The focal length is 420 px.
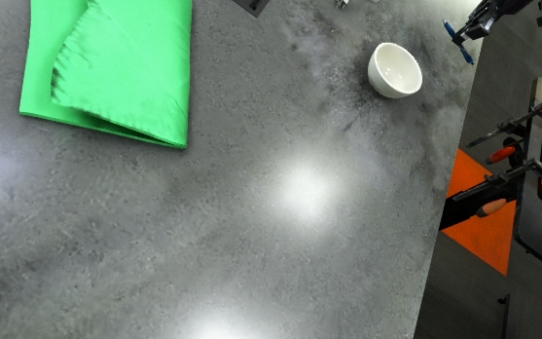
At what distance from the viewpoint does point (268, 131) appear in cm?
80.3

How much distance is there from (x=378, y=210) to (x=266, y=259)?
0.273 meters

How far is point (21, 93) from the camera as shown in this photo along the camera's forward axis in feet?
2.055

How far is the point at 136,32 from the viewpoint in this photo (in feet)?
2.370

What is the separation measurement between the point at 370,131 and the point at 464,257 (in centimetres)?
168.2

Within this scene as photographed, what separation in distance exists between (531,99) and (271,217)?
0.946m

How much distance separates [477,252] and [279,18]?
1951 millimetres

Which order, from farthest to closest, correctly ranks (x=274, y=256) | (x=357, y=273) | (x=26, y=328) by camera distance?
(x=357, y=273), (x=274, y=256), (x=26, y=328)

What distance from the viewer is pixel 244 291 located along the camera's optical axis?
659 millimetres

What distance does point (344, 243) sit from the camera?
2.552 ft

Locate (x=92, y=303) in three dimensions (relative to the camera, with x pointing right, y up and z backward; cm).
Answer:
(-24.2, -18.2, -56.1)

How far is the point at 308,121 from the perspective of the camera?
2.809 ft

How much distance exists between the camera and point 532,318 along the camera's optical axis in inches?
91.28

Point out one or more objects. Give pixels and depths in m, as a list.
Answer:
- green folded cloth [104, 78]: 0.649 m
- white bowl [386, 59]: 1.000 m

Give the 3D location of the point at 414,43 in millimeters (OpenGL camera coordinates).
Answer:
(371, 326, -1116)

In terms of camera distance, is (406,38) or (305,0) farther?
(406,38)

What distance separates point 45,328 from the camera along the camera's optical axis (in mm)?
526
